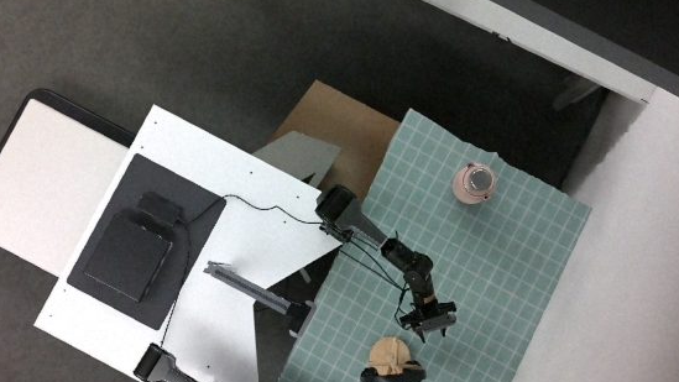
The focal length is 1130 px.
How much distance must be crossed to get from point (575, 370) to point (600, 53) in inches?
59.39

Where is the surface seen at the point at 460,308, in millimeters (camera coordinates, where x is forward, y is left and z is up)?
(3254, -348, -338)

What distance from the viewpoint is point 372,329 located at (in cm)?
324.4

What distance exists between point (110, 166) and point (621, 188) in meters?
1.425

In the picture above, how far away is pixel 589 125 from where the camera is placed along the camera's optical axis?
3.989 metres

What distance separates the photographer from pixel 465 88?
406.2cm

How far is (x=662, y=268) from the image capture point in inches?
91.81

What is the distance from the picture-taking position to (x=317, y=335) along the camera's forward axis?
3.238 meters

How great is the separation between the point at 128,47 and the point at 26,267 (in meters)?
0.865

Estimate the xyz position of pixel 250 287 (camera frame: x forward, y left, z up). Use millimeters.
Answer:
(2600, 205, -223)

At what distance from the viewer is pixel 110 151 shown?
323.2 centimetres

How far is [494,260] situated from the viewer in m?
3.268

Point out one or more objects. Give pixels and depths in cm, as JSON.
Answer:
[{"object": "black headphones", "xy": [412, 376], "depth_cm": 293.8}]

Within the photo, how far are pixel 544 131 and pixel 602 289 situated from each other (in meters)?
1.411

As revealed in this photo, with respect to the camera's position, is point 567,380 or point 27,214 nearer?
point 567,380

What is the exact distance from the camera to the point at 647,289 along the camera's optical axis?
236.4 centimetres

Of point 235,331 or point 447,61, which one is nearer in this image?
point 235,331

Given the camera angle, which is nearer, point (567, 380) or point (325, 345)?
point (567, 380)
